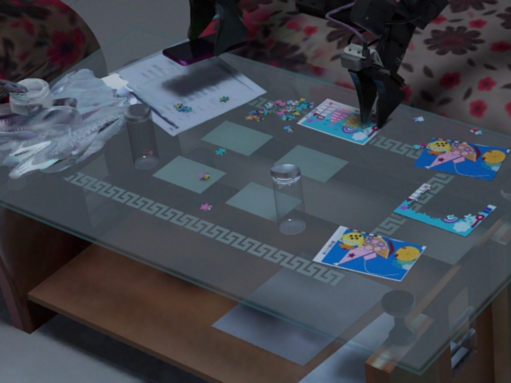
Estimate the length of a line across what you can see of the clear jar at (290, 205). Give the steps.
Physical span ≈ 5.1 cm
Endpoints: (275, 207), (304, 204)
Span in pixels = sqrt((304 - 275)^2 + (207 - 204)^2) = 29 px
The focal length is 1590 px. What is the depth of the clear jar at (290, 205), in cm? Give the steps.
Depth = focal length * physical span / span in pixels = 1590 * 5.1 / 29 = 279.6 cm
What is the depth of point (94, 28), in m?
4.483
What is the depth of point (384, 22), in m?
3.003
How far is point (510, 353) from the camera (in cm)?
301.3
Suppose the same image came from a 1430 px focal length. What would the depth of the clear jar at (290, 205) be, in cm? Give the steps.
Depth = focal length * physical span / span in pixels = 1430 * 5.1 / 29 = 251.5 cm
